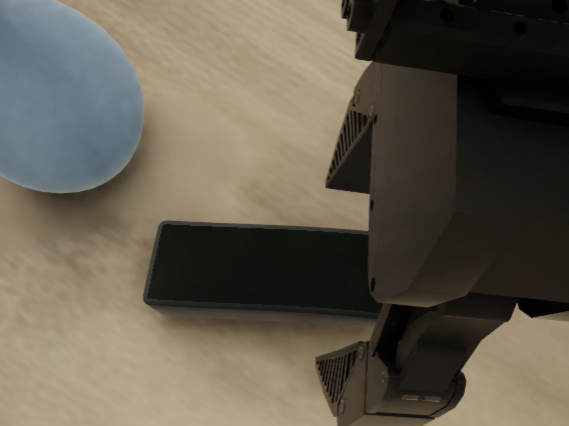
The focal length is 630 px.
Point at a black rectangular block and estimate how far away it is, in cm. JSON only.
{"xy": [277, 259], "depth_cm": 29.4}
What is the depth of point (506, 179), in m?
0.113
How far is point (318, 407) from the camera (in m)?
0.313
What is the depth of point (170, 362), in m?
0.321
